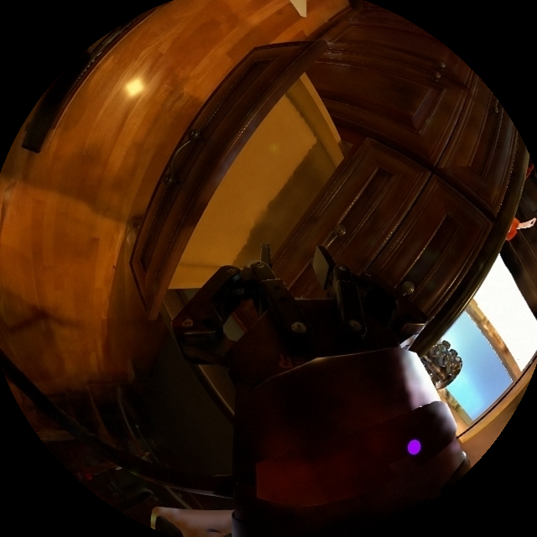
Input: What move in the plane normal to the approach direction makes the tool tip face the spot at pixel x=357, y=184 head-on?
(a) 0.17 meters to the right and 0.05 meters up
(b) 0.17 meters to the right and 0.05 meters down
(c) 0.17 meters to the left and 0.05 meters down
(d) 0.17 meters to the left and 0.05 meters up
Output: a
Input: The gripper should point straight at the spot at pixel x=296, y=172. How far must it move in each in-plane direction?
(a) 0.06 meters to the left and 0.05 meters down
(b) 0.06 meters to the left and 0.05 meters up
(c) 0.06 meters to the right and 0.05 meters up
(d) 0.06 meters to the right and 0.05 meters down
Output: c
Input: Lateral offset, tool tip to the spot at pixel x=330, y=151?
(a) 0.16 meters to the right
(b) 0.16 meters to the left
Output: a
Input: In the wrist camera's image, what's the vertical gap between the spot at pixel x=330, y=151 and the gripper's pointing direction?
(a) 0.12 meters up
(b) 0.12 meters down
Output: a
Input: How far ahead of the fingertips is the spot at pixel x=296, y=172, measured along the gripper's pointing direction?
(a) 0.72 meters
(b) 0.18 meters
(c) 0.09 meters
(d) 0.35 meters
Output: d
